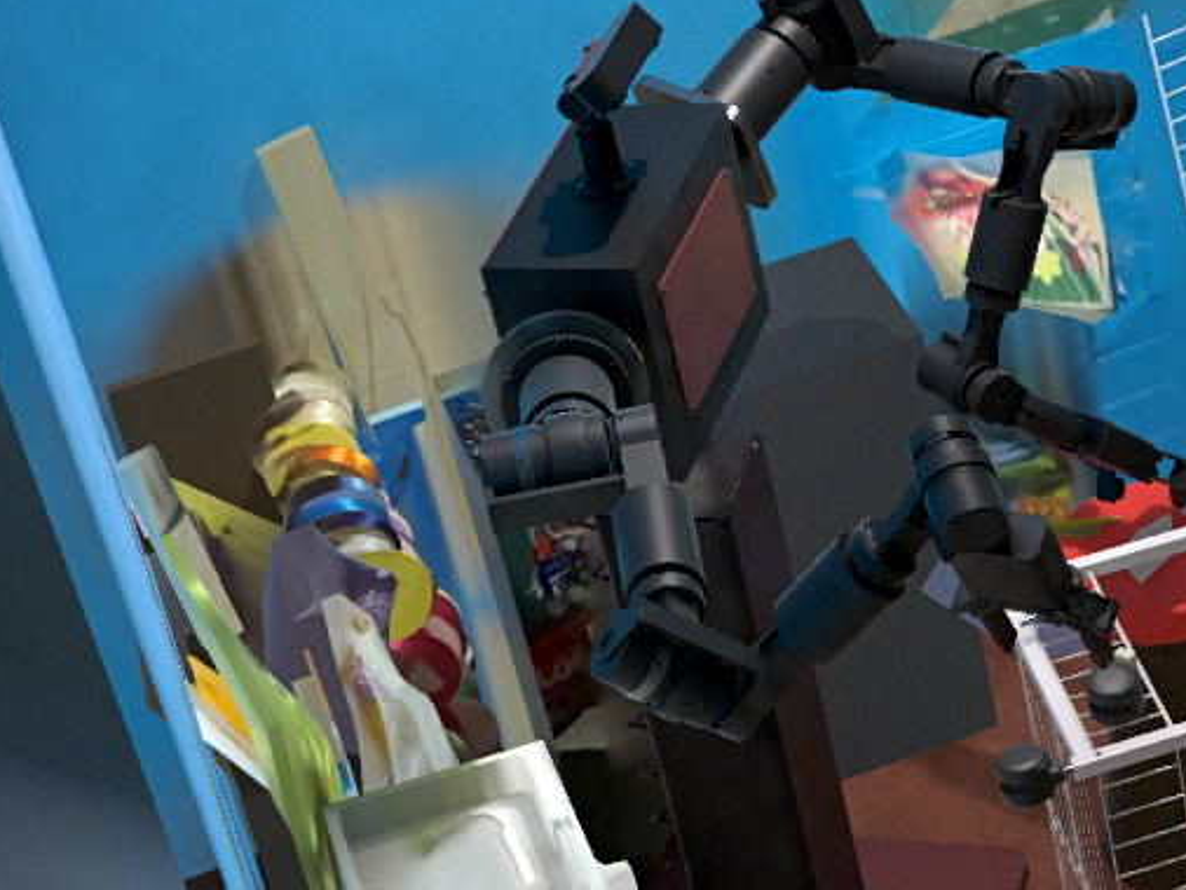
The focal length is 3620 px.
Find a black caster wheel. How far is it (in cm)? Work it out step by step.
Pixel: (1112, 687)
Endpoints: (1085, 691), (1141, 683)
Size in the image = √((1141 - 1085)² + (691 - 683)²) = 57 px
Real size ≈ 5.2 cm
Distance from the camera = focal length × real size / size in the image = 3620 × 5.2 / 57 = 330.2 cm
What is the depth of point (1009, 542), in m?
3.090
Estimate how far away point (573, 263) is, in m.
3.607
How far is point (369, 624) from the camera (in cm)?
390.0
